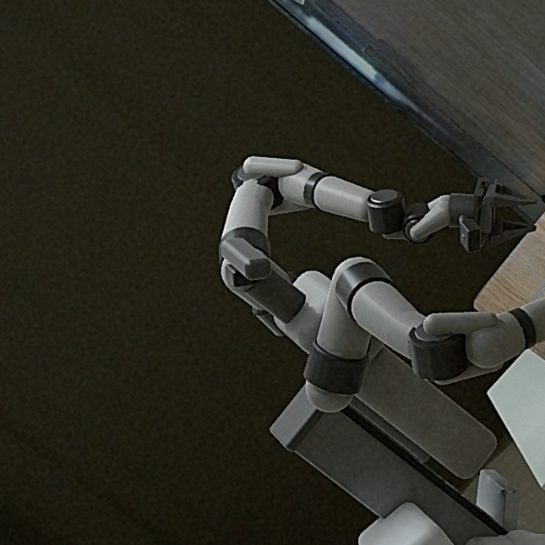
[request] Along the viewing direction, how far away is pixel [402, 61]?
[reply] 6.02m
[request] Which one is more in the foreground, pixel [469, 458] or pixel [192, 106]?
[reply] pixel [469, 458]
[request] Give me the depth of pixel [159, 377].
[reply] 6.01m
